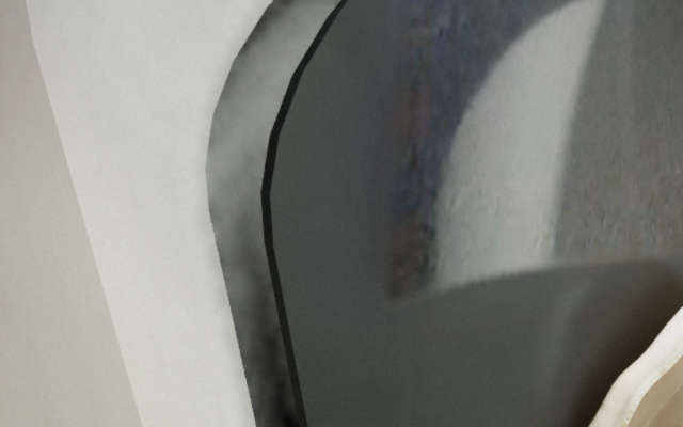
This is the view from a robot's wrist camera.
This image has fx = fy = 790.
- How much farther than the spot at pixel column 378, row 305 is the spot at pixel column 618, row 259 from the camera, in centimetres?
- ~6.8 cm
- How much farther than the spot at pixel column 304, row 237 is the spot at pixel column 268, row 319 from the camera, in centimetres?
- ~6.0 cm
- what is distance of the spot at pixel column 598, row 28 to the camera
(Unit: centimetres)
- ~25.2 cm
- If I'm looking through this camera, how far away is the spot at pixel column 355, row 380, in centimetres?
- ~22.5 cm
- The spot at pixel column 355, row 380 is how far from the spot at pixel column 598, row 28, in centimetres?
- ~13.4 cm
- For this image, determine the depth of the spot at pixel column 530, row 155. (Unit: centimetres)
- ~24.5 cm
